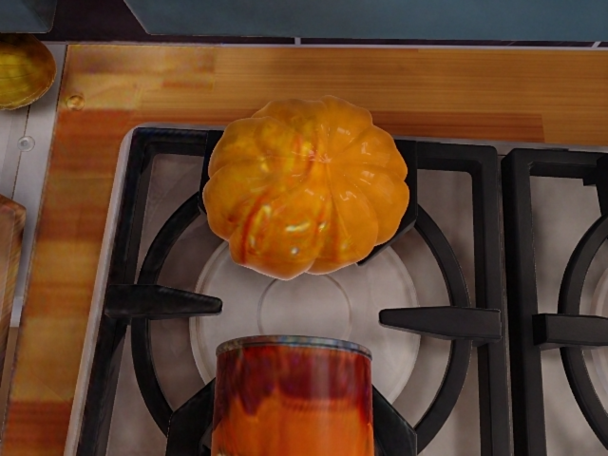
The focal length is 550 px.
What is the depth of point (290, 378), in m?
0.136
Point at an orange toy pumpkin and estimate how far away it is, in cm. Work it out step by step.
Position in the image: (335, 182)
Edges: (214, 233), (393, 140)
Apparent size = sqrt((393 - 214)**2 + (233 - 140)**2) = 202 px
Physical size ~ 6.0 cm
Depth = focal length * physical size / apparent size = 550 * 6.0 / 202 = 16.3 cm
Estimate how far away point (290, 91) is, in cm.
23.9
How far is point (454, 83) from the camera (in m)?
0.239
